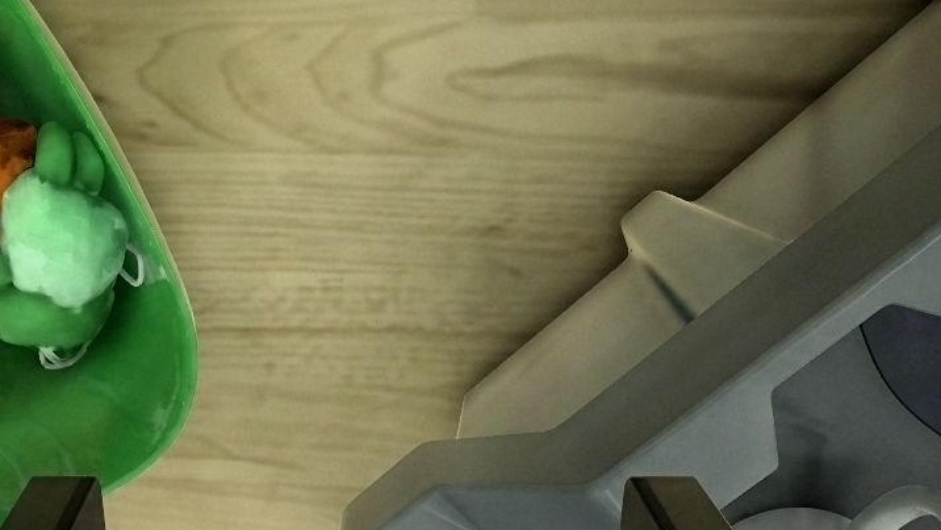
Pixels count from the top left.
Input: Need the green plush turtle at [44, 220]'s length. Tell me briefly.
Output: It measures roughly 71 millimeters.
Input: how wide would u say the green plush turtle at [44, 220] is
Tell me briefly.
Output: roughly 41 millimeters
Input: the depth at the green plush turtle at [44, 220]? Tell me briefly.
Output: Maybe 286 millimeters.
